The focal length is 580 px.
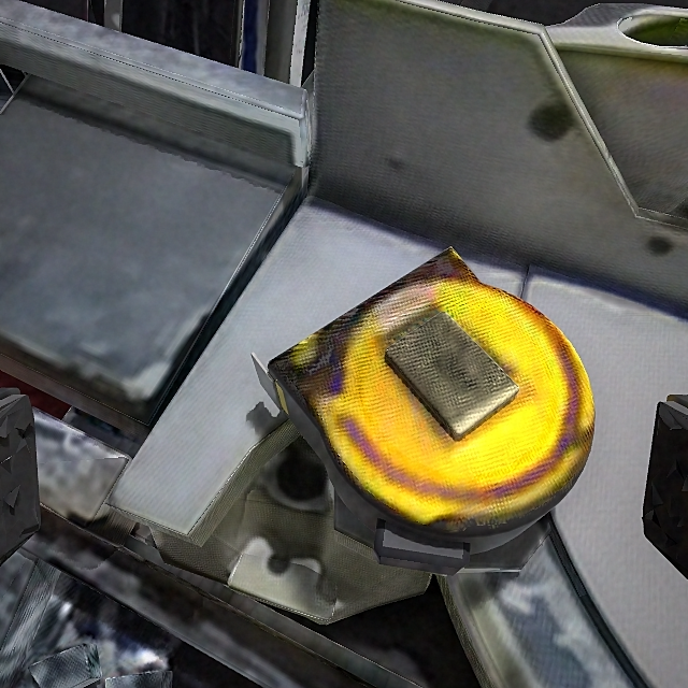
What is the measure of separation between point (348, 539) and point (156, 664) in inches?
5.00

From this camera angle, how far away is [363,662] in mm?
234

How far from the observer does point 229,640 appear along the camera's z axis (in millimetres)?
208

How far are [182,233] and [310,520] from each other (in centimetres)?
11.6

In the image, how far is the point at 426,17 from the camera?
0.155 m

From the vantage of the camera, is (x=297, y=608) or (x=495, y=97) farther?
(x=297, y=608)

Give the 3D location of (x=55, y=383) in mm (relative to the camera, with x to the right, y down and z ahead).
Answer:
(-97, 13, 194)

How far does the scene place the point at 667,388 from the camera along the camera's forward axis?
184mm

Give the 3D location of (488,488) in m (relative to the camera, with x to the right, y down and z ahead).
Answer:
(0.033, 0.033, 0.131)

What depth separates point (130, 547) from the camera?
25.7 centimetres

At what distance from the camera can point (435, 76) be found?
169 mm

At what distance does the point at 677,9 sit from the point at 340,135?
105 millimetres

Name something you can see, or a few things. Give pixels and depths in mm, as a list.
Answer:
- metal scrap [63, 665]: 222 mm

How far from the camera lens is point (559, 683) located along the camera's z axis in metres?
0.149

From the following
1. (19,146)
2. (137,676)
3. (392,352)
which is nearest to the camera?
(392,352)

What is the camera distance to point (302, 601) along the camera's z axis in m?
0.204

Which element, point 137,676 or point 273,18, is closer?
point 137,676

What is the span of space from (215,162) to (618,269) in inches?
6.28
